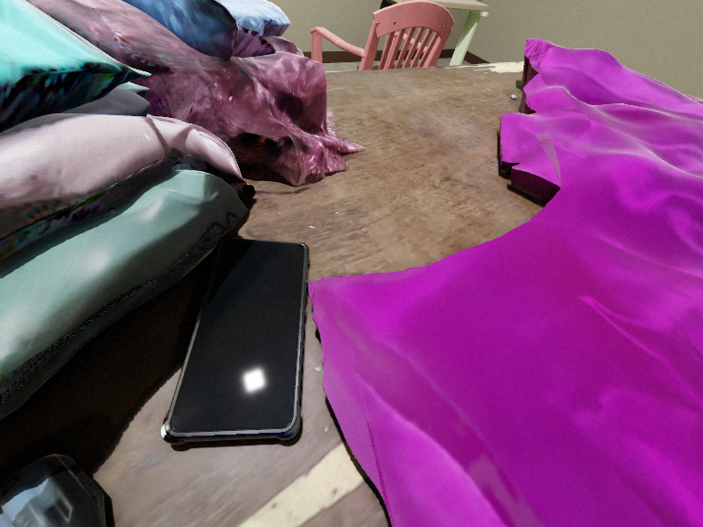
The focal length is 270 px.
depth of the black smartphone at x=251, y=338
Report lengths in inches.
Answer:
~8.1 inches
Compute the norm of the vector from the black smartphone at x=251, y=338 to the pink-red chair at x=402, y=12. Report lengths in inches.
Answer:
~53.6 inches
What depth would a depth sensor at the camera report for the pink-red chair at x=402, y=12, in inches?
Answer:
~41.7 inches
Say the depth of the point at x=319, y=208. Report lengths in inches.
Answer:
~12.8 inches
I'd like to know the distance between the point at x=545, y=308 and the point at x=319, y=208. Report lengths in inches.
Answer:
~10.1 inches
How far away does the point at x=470, y=315 sit from the point where this was shot, in inches?
Answer:
~9.8 inches
Compare the depth of the point at x=513, y=307 and the point at x=108, y=219; which is closer to the camera?
Answer:
The point at x=108, y=219
Measure the straight-line distance from the point at x=511, y=119 to the point at x=470, y=315. Report lengths in inches.
Answer:
~17.7 inches
